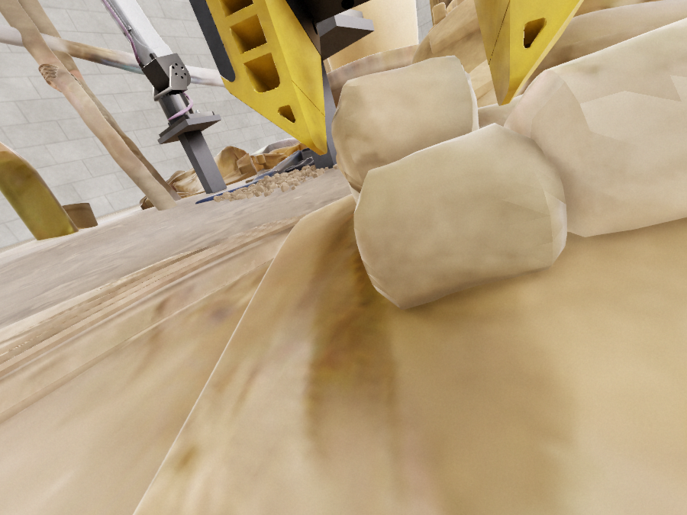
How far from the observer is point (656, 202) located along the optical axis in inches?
1.85

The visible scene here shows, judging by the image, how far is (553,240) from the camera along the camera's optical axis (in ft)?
0.168

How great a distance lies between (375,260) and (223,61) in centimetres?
9.1

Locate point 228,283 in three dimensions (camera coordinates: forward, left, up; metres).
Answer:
(0.174, 0.071, -0.016)

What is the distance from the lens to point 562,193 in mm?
52

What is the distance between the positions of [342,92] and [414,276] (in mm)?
65

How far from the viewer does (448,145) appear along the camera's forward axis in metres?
0.063

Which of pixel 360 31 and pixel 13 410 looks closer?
pixel 13 410

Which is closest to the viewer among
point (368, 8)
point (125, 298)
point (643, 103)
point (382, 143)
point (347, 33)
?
point (643, 103)

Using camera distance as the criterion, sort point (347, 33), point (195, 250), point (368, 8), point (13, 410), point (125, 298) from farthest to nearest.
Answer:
point (368, 8)
point (347, 33)
point (195, 250)
point (125, 298)
point (13, 410)

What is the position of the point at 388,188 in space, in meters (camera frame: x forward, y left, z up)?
(0.062, -0.011, 0.016)

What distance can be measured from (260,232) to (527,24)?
0.181 metres

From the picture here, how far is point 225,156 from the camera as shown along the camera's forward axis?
951 millimetres

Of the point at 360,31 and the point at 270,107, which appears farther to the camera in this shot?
the point at 360,31

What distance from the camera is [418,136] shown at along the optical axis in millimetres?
79

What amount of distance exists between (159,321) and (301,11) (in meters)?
0.170

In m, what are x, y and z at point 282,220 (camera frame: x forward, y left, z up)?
(0.217, 0.047, 0.030)

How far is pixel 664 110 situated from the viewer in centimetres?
4.2

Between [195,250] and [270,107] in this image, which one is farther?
[195,250]

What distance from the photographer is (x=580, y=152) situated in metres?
0.048

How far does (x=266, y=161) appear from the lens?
980mm

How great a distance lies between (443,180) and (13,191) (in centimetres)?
101.9
